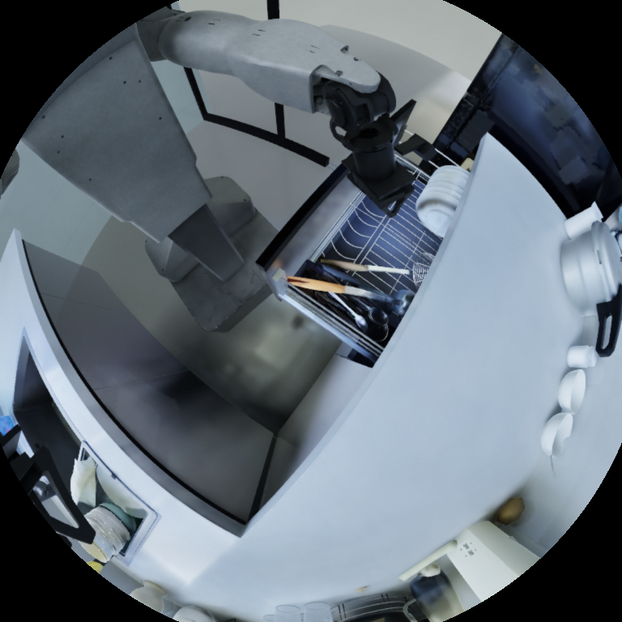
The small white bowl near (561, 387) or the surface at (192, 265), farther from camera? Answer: the surface at (192, 265)
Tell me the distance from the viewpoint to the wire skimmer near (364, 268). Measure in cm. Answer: 60.1 centimetres
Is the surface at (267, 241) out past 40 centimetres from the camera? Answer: yes
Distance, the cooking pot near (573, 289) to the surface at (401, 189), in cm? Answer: 59.0 centimetres
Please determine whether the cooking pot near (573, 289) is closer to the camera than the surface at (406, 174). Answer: no
